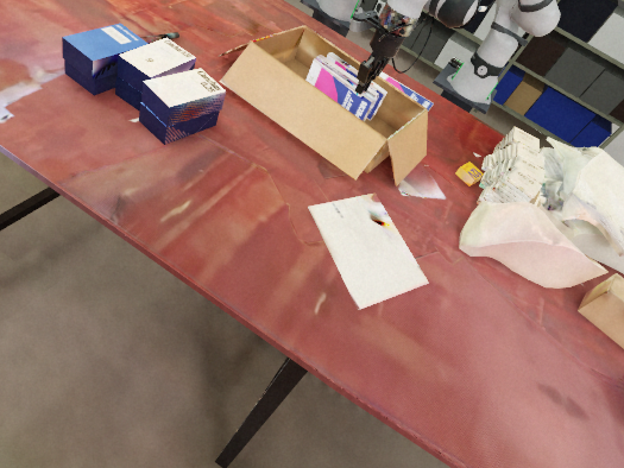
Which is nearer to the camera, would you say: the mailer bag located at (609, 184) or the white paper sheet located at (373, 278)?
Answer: It looks like the white paper sheet is nearer.
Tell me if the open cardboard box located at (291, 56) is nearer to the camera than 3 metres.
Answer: yes
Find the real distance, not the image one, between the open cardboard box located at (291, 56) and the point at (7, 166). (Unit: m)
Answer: Best guess: 1.43 metres.
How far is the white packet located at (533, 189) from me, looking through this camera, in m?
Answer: 1.25 metres.
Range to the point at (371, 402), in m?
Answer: The depth is 0.80 metres.
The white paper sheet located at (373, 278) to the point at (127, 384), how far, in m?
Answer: 1.11 metres or so.
